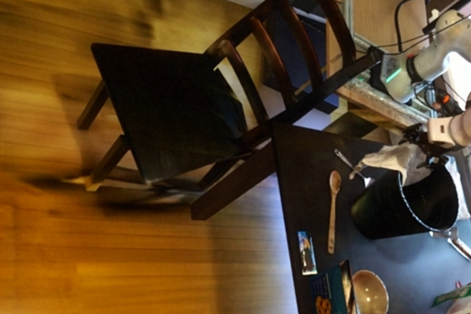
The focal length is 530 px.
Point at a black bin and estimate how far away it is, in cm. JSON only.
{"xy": [432, 195], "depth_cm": 175.5}
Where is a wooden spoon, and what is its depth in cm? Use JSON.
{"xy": [334, 181], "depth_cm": 177.9}
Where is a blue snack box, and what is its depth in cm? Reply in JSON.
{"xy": [340, 301], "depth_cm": 147.1}
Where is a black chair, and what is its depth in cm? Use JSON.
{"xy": [141, 87], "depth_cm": 181.7}
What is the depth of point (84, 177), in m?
2.072
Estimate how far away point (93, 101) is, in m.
1.956
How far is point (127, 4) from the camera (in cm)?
245.2
